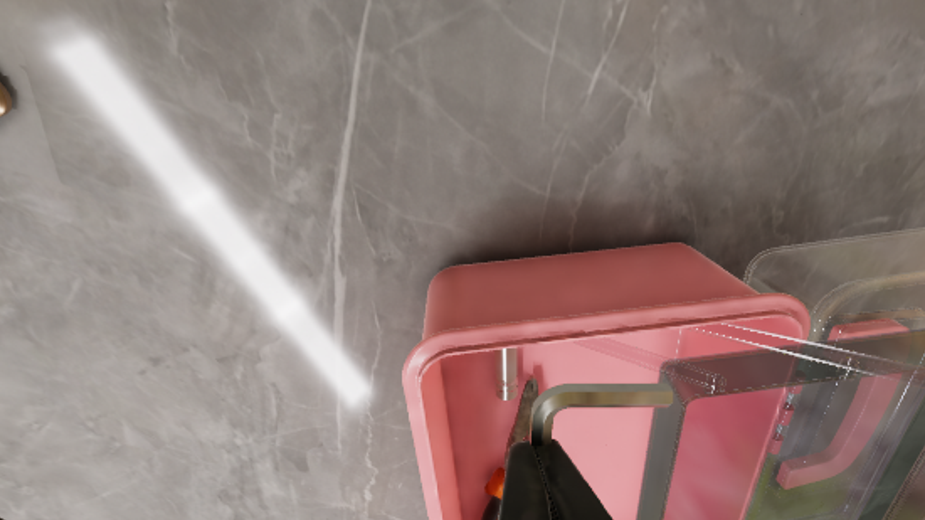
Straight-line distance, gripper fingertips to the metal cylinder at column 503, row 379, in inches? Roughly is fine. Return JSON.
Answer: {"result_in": 6}
